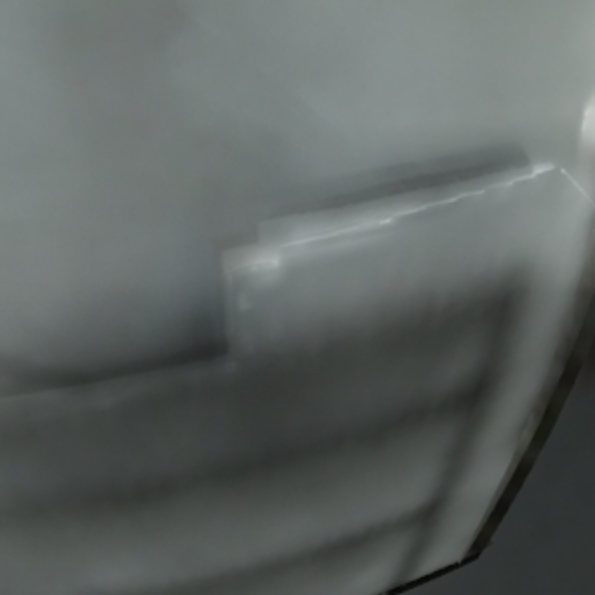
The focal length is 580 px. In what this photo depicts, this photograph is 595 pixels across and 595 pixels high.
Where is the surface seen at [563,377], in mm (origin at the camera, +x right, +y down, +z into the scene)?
(512, 162, 1037)

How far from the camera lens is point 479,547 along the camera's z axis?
1397 mm

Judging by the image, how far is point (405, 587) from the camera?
1.327 m

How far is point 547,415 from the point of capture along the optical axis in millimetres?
1097

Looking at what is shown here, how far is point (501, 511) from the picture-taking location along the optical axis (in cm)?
129.0

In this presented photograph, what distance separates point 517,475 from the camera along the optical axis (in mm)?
1217

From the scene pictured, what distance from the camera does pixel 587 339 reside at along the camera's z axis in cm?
96.1

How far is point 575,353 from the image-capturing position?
99.6cm

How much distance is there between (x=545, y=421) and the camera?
110.6cm

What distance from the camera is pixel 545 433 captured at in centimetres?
111.0
